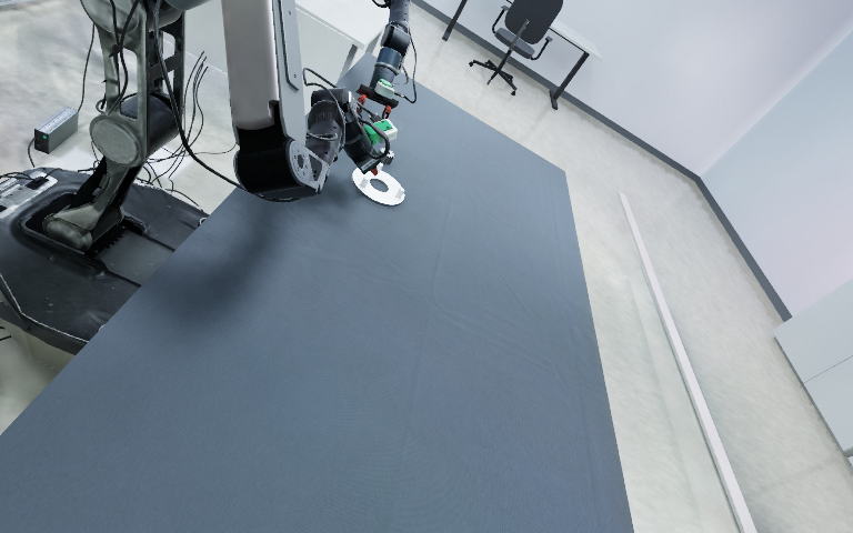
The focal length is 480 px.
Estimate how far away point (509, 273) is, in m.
1.20
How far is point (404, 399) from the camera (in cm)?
78.6
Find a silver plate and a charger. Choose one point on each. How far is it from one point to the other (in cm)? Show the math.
Silver plate: pixel (370, 192), depth ~ 113.1 cm
Charger: pixel (54, 123), depth ~ 188.3 cm
Gap across the image ~ 137.4 cm
Depth gap = 188.3 - 113.1 = 75.2 cm
Total distance = sqrt(gap across the image**2 + depth gap**2) = sqrt(137.4**2 + 75.2**2) = 156.6 cm
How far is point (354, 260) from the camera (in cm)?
95.6
